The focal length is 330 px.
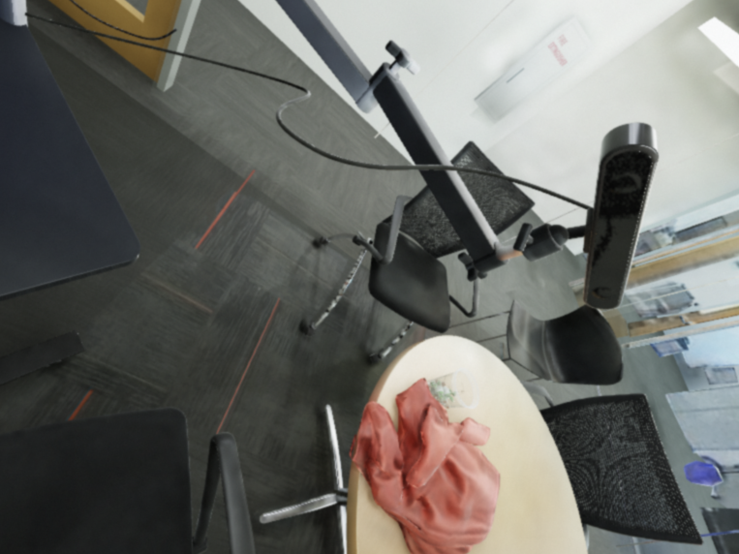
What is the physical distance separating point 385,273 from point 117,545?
1048 mm

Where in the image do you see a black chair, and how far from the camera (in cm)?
[645,419], 139.7 cm

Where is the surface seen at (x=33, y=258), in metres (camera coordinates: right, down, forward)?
(-0.343, -0.020, 0.315)

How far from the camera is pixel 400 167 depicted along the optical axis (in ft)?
0.856

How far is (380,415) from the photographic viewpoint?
2.393 feet

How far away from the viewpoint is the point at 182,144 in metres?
1.508

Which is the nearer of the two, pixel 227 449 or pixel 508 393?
pixel 227 449

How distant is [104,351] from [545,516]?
144.7 centimetres

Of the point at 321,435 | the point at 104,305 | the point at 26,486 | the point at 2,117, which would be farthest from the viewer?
the point at 321,435

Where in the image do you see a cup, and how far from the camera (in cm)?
(466, 390), 87.5 cm

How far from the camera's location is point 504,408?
1.116 metres

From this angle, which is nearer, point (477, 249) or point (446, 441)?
point (477, 249)

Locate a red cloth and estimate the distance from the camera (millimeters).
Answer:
[453,515], 718 millimeters

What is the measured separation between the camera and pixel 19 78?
14.12 inches

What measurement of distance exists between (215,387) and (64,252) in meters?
1.030

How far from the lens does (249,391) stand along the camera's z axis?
1.310 meters

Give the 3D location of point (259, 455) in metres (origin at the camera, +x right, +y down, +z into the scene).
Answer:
(-0.420, 0.664, 1.250)

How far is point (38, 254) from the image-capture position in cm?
31.8

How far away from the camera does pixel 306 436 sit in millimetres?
1405

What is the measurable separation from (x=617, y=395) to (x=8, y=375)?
2052mm
